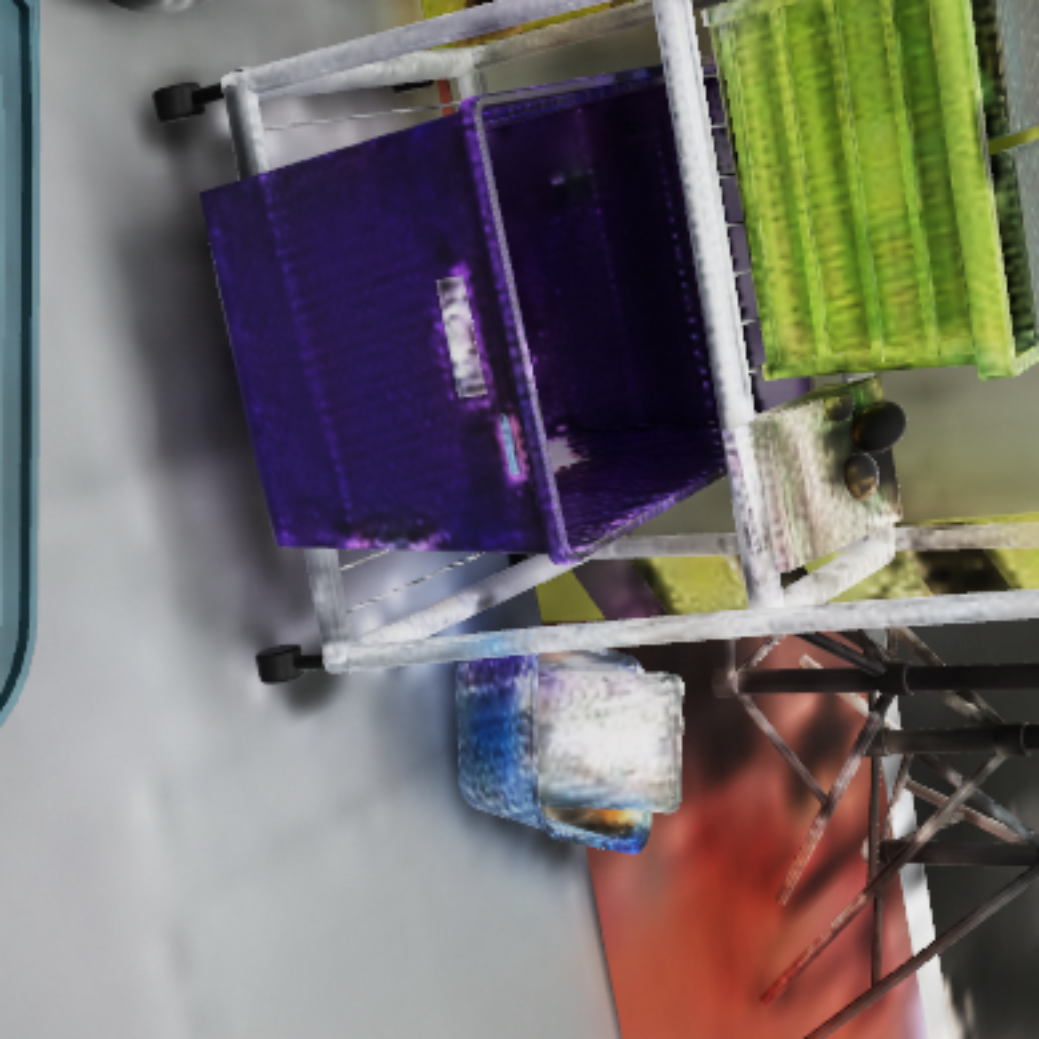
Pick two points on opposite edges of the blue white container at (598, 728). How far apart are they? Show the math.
Physical size ~ 23.0 cm
Edge pixels: (458, 749), (682, 749)
Apparent size = 682 - 458 = 224 px
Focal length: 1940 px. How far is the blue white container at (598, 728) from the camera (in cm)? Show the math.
Distance from the camera = focal length * physical size / apparent size = 1940 * 23.0 / 224 = 199.2 cm
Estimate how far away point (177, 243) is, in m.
1.724
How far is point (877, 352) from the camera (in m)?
1.535
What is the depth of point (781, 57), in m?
1.509
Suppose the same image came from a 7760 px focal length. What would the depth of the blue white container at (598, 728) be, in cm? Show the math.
Distance from the camera = focal length * physical size / apparent size = 7760 * 23.0 / 224 = 796.8 cm
